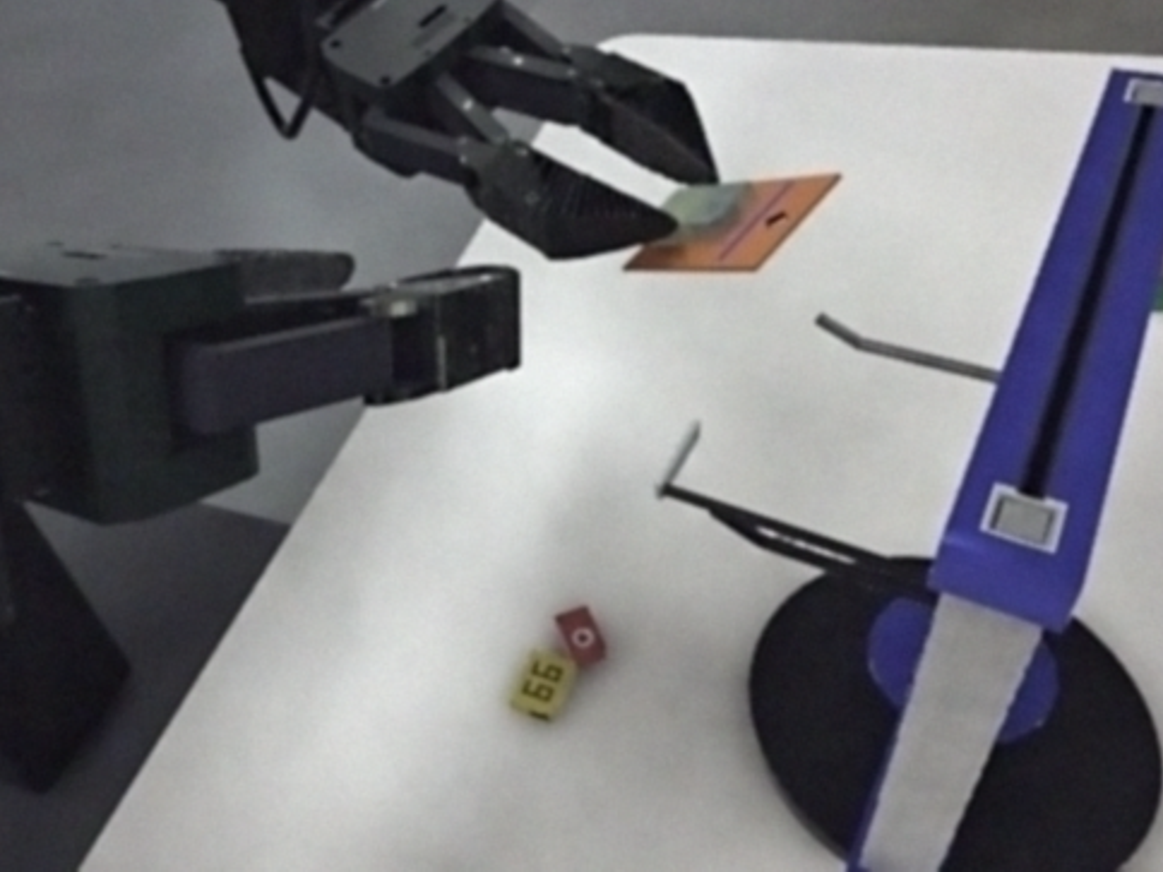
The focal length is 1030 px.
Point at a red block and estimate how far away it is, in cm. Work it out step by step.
Position in the image: (580, 644)
Edges: (568, 610), (592, 662)
Apparent span = sqrt((592 - 568)^2 + (662 - 610)^2) = 57 px
True span: about 2.5 cm
Depth = focal length * true span / apparent span = 1030 * 2.5 / 57 = 45.2 cm
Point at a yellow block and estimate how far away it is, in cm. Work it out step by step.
Position in the image: (541, 695)
Edges: (529, 715), (556, 655)
Apparent span = sqrt((556 - 529)^2 + (715 - 655)^2) = 66 px
True span: about 2.8 cm
Depth = focal length * true span / apparent span = 1030 * 2.8 / 66 = 43.7 cm
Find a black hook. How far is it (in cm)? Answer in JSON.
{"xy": [676, 462], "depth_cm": 31.2}
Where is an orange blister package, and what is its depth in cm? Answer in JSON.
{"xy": [707, 243], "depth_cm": 38.9}
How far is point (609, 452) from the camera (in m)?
0.547
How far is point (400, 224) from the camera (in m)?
2.122
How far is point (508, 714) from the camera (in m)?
0.447
